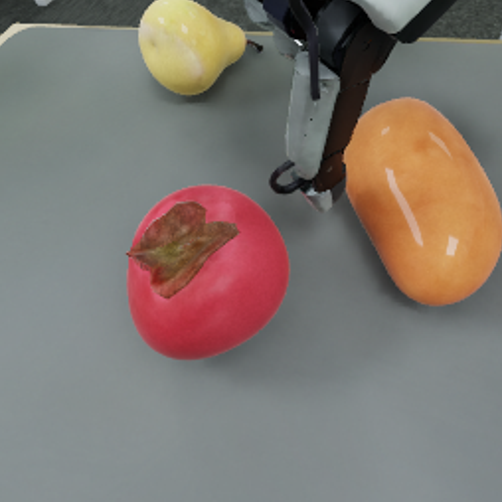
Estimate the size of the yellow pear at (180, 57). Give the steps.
True size ≈ 6.4 cm
Edges: (160, 82), (215, 16)
Size in pixels = √((215 − 160)² + (82 − 16)²) = 86 px
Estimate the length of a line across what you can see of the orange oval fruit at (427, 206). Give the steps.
True size ≈ 10.7 cm
Edges: (373, 106), (474, 292)
Size in pixels = √((474 − 373)² + (292 − 106)²) = 212 px
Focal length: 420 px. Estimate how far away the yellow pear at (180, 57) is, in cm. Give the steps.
Depth = focal length × true size ÷ size in pixels = 420 × 6.4 ÷ 86 = 31.3 cm
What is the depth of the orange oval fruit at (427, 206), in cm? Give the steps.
Depth = focal length × true size ÷ size in pixels = 420 × 10.7 ÷ 212 = 21.2 cm
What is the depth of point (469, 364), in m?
0.190
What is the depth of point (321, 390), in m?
0.194
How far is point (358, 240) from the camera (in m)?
0.238
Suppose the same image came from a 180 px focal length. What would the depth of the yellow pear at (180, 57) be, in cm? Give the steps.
Depth = focal length × true size ÷ size in pixels = 180 × 6.4 ÷ 86 = 13.4 cm
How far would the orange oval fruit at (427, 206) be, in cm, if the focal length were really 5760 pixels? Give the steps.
Depth = focal length × true size ÷ size in pixels = 5760 × 10.7 ÷ 212 = 290.7 cm
